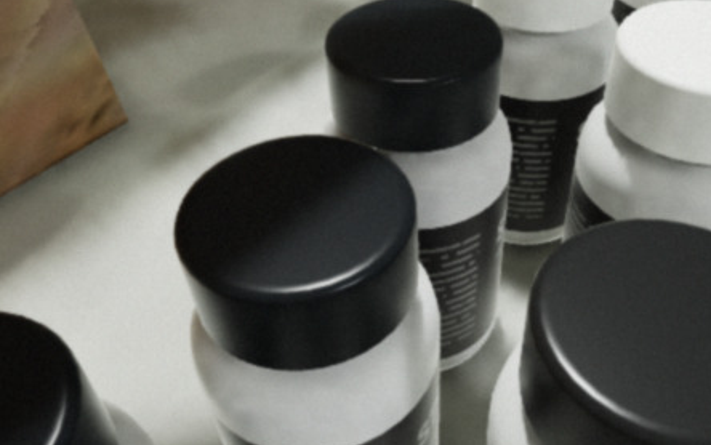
In this image, the depth of the black capped bottle @ (x=300, y=216) is roughly 11.7 cm.
Of the point at (x=212, y=170) and the point at (x=583, y=40), the one nearer the lens is the point at (x=212, y=170).
The distance from the camera to the point at (x=53, y=95) comes out to 28.0 cm.
From the viewpoint of this photo, the point at (x=136, y=335) is 23.0 cm away.
